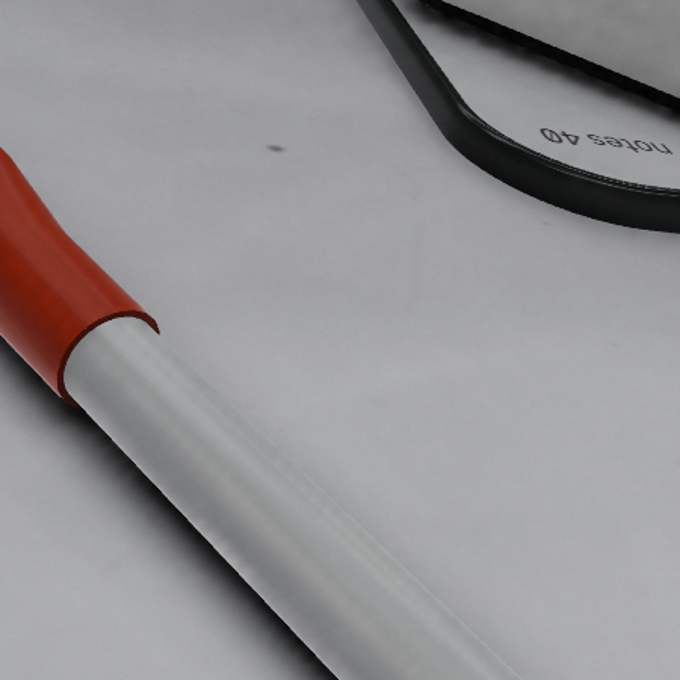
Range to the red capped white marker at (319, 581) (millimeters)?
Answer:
80 mm
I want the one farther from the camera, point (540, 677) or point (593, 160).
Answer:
point (593, 160)
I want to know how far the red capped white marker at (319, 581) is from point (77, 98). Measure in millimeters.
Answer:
112 mm
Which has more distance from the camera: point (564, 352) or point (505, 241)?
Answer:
point (505, 241)
